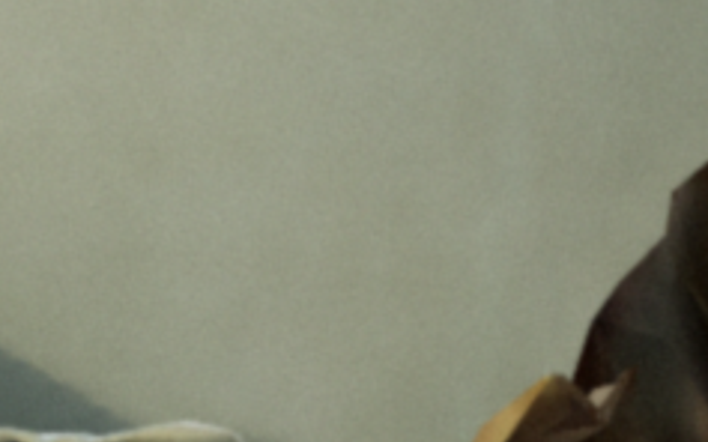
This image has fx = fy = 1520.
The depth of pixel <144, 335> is two hundred sixty-seven millimetres.
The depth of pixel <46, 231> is two hundred sixty-nine millimetres.
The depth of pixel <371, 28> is two hundred forty-three millimetres.
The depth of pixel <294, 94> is two hundred forty-nine millimetres.
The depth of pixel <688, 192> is one hundred forty-seven millimetres.
